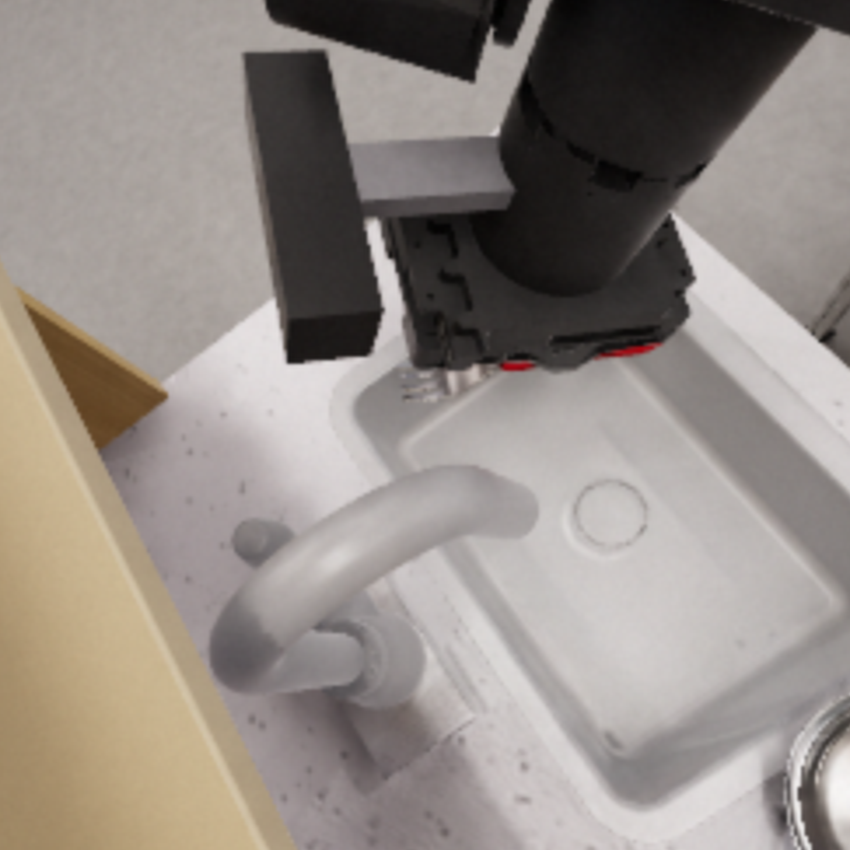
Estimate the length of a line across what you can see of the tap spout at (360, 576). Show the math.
Physical span ≈ 8.3 cm
Edges: (227, 688), (489, 469)
Apparent span = √((489 - 227)² + (688 - 469)²) = 341 px
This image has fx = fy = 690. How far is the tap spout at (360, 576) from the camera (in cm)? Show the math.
Depth = focal length · physical span / apparent span = 690 · 8.3 / 341 = 16.8 cm
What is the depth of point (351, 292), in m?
0.179
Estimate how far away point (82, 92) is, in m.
1.423
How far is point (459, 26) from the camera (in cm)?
15.0
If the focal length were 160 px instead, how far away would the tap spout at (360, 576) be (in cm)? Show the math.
Depth = focal length · physical span / apparent span = 160 · 8.3 / 341 = 3.9 cm
